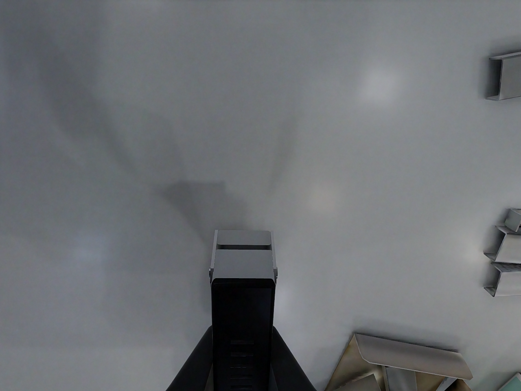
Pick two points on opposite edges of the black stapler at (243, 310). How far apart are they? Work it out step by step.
Physical span ~ 1.3 cm
Endpoints: (211, 310), (273, 310)
Span in the image = 273 - 211 = 62 px
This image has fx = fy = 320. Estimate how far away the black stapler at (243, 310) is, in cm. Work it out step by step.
Distance = focal length * physical span / span in the image = 320 * 1.3 / 62 = 6.7 cm
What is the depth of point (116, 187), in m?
0.11
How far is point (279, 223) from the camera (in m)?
0.12
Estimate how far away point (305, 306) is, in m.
0.13
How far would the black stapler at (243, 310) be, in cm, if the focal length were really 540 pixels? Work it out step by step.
Distance = focal length * physical span / span in the image = 540 * 1.3 / 62 = 11.3 cm
